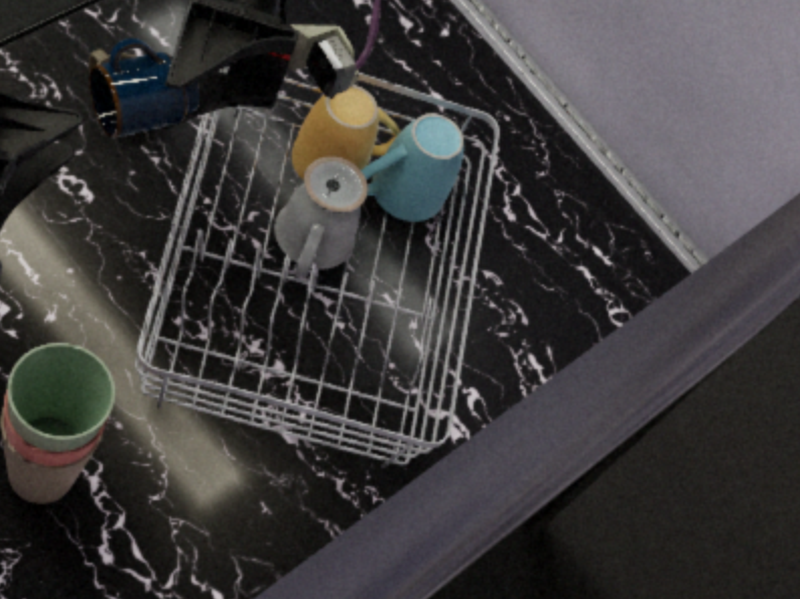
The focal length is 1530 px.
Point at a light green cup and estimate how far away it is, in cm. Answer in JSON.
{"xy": [61, 378], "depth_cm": 134.0}
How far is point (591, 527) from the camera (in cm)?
247.6
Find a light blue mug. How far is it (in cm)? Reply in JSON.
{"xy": [428, 148], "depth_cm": 158.9}
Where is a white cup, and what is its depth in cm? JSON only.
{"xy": [323, 208], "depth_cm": 152.6}
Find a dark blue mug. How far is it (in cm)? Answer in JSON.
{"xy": [140, 81], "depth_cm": 131.3}
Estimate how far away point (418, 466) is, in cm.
157.2
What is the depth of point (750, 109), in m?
1.677
